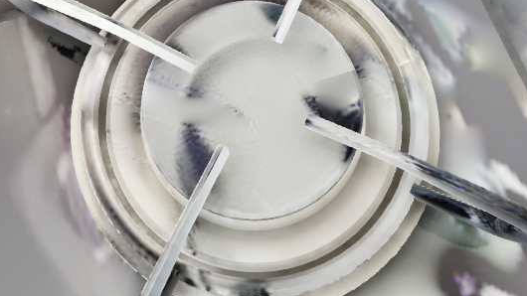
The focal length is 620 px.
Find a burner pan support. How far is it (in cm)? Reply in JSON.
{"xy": [514, 214], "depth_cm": 16.7}
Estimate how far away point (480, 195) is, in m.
0.168
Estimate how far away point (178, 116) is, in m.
0.201
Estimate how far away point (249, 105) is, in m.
0.200
